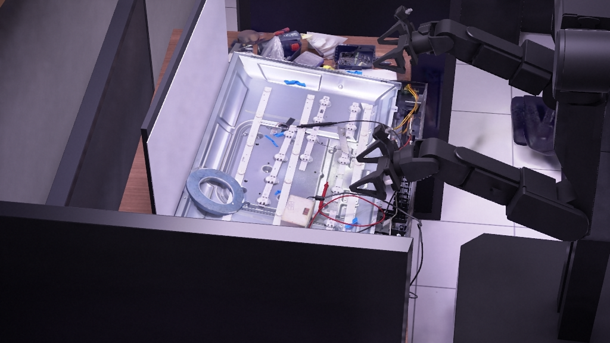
The blue tape roll located at x=237, y=193 has a depth from the camera of 2.52 meters.
The scene depth at the opened television located at x=220, y=153 is 2.61 meters.
Of point x=277, y=3 and point x=170, y=199, the one in front from the camera's view is point x=170, y=199.
In camera coordinates, the led strip located at x=302, y=157 has a depth of 2.63 meters.
Seen from the camera, point x=542, y=85 lies at a depth of 2.78 meters.
Point x=2, y=184 appears at a camera distance of 2.69 meters.
The depth of point x=304, y=101 is 2.81 meters.
The distance between the camera and point x=52, y=181 comes out to 3.02 meters.
